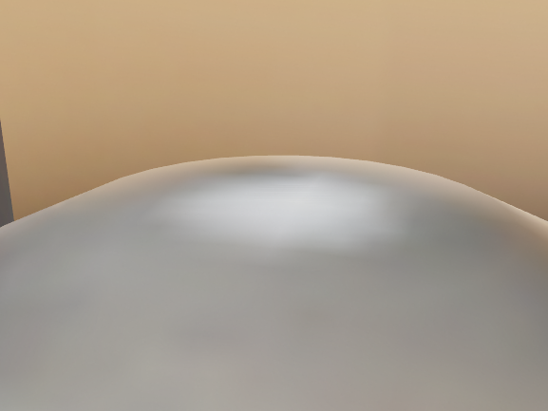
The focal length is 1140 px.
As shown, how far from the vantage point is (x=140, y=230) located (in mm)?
61

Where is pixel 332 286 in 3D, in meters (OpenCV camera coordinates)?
(0.003, 0.004, 0.055)

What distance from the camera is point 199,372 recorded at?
5.0 centimetres

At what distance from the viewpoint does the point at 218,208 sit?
2.51 inches

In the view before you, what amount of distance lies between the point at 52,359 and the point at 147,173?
0.022m

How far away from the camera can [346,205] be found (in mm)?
64

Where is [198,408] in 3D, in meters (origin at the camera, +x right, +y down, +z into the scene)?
(-0.003, 0.009, 0.049)

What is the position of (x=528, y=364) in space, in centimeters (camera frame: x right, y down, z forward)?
(1.2, 0.7, 5.2)

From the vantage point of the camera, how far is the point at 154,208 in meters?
0.064

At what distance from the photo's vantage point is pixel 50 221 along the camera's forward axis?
6.4 cm

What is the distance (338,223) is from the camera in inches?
2.42

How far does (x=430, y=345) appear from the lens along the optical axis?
0.051m

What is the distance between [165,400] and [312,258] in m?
0.012

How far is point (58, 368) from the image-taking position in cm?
5.2
